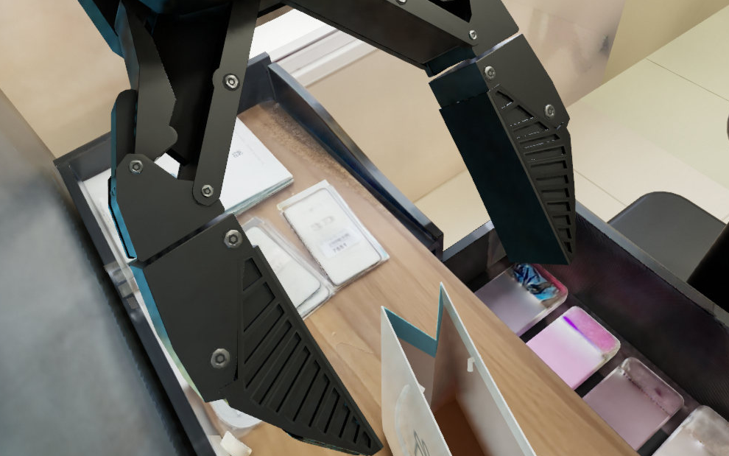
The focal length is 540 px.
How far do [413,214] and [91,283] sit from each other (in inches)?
15.09

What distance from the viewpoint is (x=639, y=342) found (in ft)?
2.31

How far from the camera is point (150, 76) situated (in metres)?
0.12

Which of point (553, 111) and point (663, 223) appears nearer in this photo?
point (553, 111)

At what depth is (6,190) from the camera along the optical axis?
0.48m

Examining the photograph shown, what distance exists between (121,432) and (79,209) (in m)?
0.39

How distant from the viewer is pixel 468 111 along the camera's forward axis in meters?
0.18

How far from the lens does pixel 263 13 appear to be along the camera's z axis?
0.521 ft

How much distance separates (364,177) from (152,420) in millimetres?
404

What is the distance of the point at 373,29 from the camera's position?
0.545 feet

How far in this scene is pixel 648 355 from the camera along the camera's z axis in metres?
0.70

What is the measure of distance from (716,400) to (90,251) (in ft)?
2.58

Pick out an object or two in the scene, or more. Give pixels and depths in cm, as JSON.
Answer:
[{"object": "screen protector packet", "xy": [313, 221], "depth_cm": 70.7}]

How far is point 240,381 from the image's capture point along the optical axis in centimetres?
12.6

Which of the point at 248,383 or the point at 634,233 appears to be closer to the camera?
the point at 248,383

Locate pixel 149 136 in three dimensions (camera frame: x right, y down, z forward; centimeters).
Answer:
(-4.9, -2.1, 12.1)

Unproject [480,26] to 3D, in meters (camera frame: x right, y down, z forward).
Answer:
(0.036, -0.063, 0.167)

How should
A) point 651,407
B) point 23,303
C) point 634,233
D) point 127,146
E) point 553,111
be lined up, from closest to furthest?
1. point 127,146
2. point 553,111
3. point 23,303
4. point 651,407
5. point 634,233
